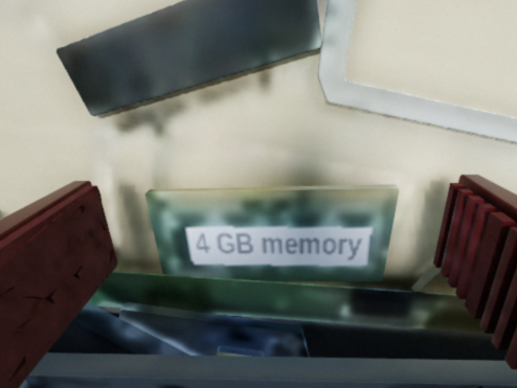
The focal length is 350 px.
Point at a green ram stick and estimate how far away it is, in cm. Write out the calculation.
Location: (301, 217)
Endpoints: (153, 232), (391, 232)
Size in the image = 391 - 153 = 238 px
Real size ≈ 6.7 cm
Depth = focal length · real size / size in the image = 350 · 6.7 / 238 = 9.9 cm
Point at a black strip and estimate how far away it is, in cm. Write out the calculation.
Location: (282, 15)
Endpoints: (70, 77), (316, 3)
Size in the image = √((316 - 70)² + (77 - 3)²) = 257 px
Real size ≈ 5.9 cm
Depth = focal length · real size / size in the image = 350 · 5.9 / 257 = 8.0 cm
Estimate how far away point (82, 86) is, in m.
0.082
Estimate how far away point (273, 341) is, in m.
0.108
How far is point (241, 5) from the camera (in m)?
0.074
